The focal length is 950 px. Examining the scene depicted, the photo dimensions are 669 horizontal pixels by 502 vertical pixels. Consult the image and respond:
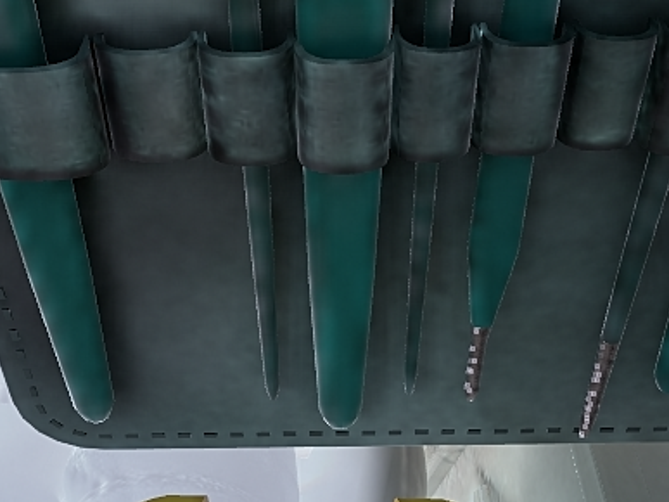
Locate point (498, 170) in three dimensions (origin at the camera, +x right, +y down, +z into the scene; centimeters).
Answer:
(1.7, -0.9, 10.1)

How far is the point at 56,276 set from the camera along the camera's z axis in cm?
10.6

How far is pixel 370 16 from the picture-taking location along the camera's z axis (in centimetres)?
8.6

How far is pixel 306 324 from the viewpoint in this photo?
119 mm

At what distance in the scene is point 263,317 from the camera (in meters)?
0.115

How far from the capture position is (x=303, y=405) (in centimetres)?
12.9

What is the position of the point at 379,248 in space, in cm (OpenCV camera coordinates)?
(0.5, 0.0, 11.0)

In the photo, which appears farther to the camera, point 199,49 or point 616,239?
point 616,239

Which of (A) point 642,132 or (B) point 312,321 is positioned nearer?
(A) point 642,132

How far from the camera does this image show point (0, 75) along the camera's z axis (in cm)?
8.6

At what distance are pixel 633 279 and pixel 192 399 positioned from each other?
59 mm

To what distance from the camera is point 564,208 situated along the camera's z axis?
0.107 meters

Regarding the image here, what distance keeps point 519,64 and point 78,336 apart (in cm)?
6.0

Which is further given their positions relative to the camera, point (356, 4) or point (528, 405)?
point (528, 405)

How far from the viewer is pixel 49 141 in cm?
9.1

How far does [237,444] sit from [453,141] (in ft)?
0.201
